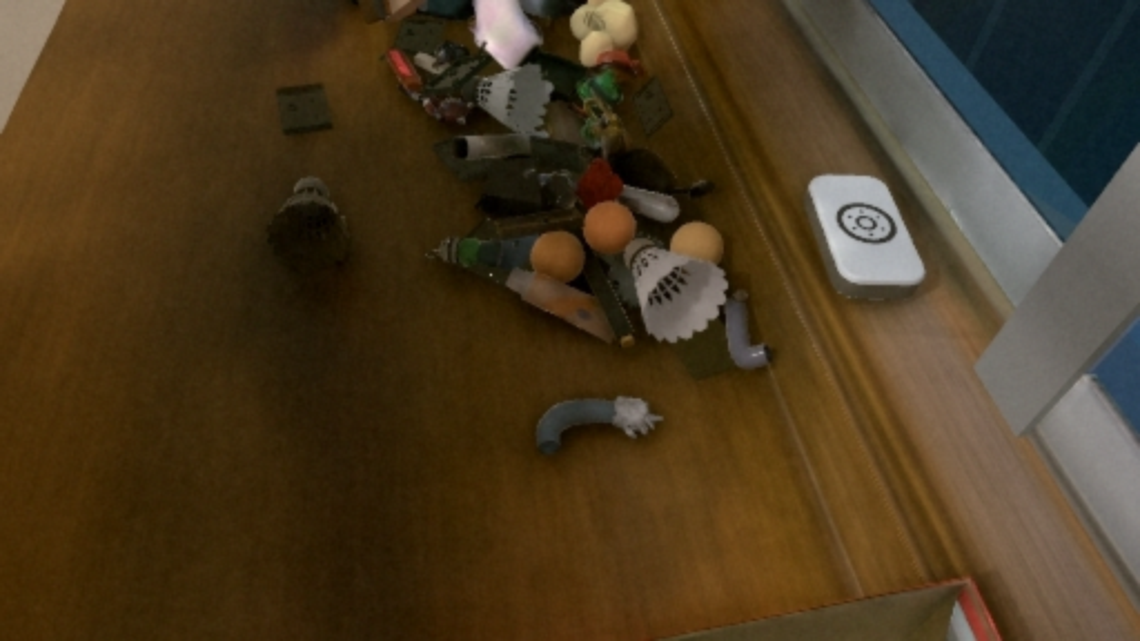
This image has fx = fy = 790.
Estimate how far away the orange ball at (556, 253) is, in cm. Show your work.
True span ≈ 3.8 cm
Edge pixels: (534, 244), (583, 265)
Span in the image = √((583 - 534)² + (265 - 244)²) = 53 px
Depth = focal length × true span / span in the image = 790 × 3.8 / 53 = 56.6 cm
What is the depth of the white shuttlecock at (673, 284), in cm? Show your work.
True span ≈ 5.9 cm
Edge pixels: (639, 296), (723, 269)
Span in the image = √((723 - 639)² + (296 - 269)²) = 88 px
Depth = focal length × true span / span in the image = 790 × 5.9 / 88 = 53.0 cm
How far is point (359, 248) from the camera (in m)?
0.587
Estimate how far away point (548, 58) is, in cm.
76.7
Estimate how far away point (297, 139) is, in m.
0.666
